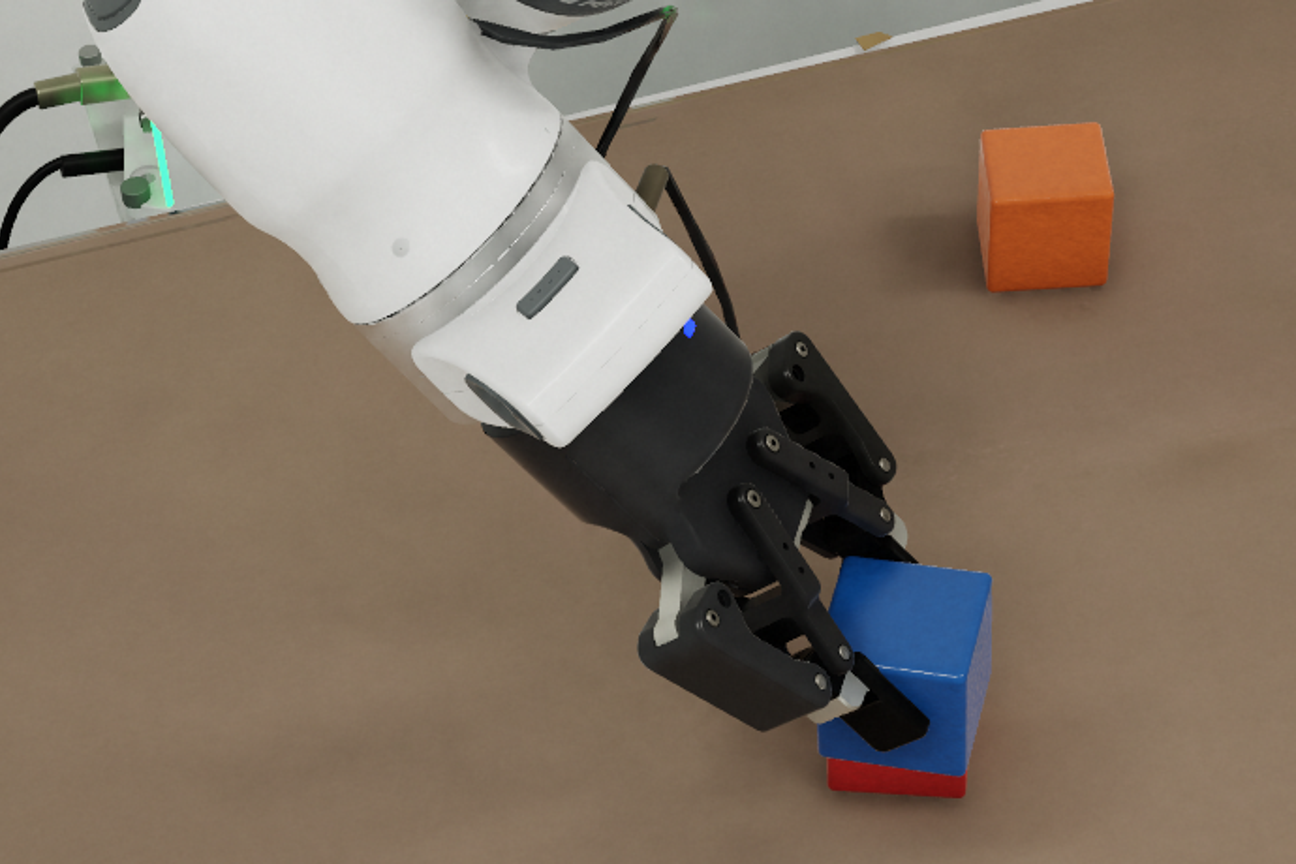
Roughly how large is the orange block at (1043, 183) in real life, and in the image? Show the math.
Physical size ≈ 6.7 cm
Endpoints: (1040, 125), (1050, 289)
Apparent size = √((1050 - 1040)² + (289 - 125)²) = 164 px
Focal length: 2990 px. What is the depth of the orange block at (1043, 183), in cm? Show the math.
Depth = focal length · physical size / apparent size = 2990 · 6.7 / 164 = 122.2 cm
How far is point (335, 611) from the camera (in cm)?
116.4
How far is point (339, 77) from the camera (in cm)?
83.0
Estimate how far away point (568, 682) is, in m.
1.124
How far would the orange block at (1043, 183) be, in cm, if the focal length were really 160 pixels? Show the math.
Depth = focal length · physical size / apparent size = 160 · 6.7 / 164 = 6.5 cm
